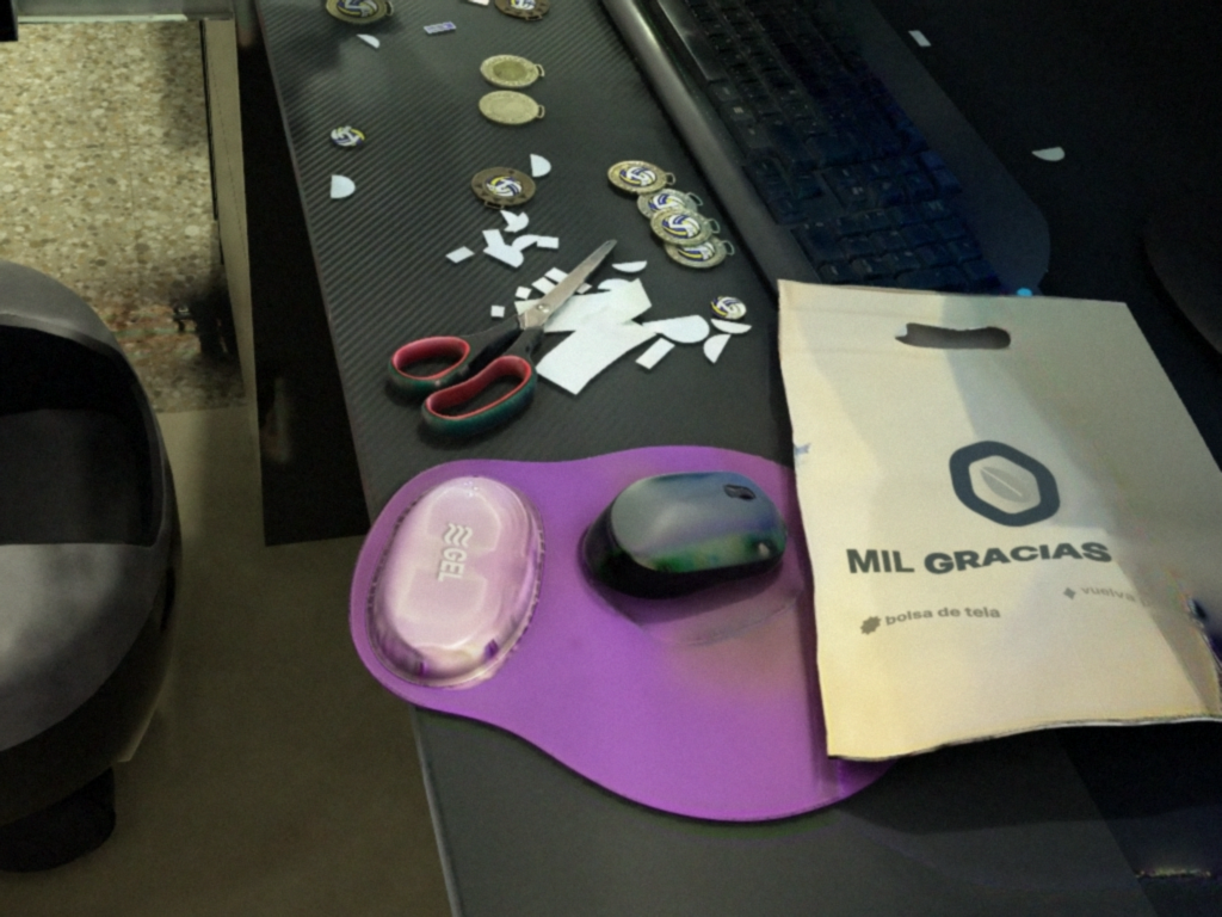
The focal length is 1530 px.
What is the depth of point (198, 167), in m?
2.215
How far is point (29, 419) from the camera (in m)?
1.493
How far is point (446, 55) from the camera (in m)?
0.981
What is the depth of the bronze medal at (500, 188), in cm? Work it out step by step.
True size: about 3.7 cm
Endpoints: (471, 188), (535, 188)
Size in pixels = 535 - 471 = 64 px
Distance = focal length * true size / size in pixels = 1530 * 3.7 / 64 = 88.5 cm
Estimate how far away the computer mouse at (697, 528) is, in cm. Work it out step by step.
True size: about 9.2 cm
Endpoints: (584, 557), (777, 508)
Size in pixels = sqrt((777 - 584)^2 + (557 - 508)^2) = 199 px
Distance = focal length * true size / size in pixels = 1530 * 9.2 / 199 = 70.7 cm
